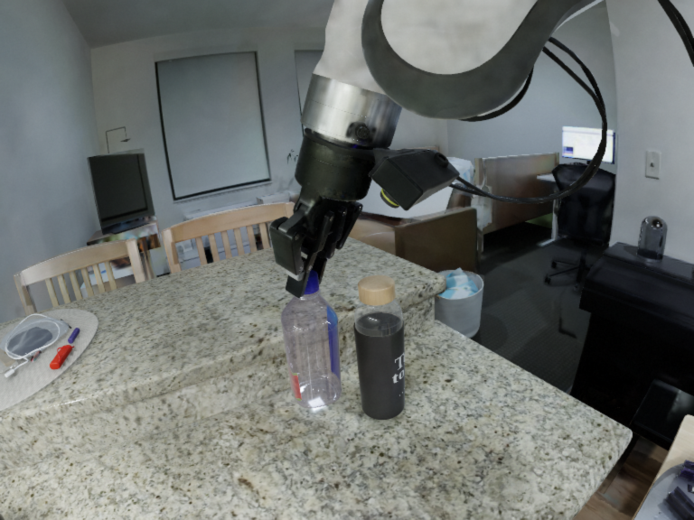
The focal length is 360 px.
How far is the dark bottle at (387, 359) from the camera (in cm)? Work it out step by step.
Physical size ~ 6.9 cm
Edges: (357, 361), (404, 358)
Size in pixels = sqrt((404 - 357)**2 + (361 - 358)**2) = 47 px
Depth = focal length * physical size / size in pixels = 360 * 6.9 / 47 = 52.9 cm
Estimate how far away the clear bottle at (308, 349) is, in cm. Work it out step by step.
Physical size ~ 6.6 cm
Edges: (285, 353), (339, 345)
Size in pixels = sqrt((339 - 285)**2 + (353 - 345)**2) = 55 px
Depth = focal length * physical size / size in pixels = 360 * 6.6 / 55 = 43.2 cm
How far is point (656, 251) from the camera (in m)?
1.08
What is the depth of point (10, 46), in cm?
91.6
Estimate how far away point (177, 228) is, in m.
1.07
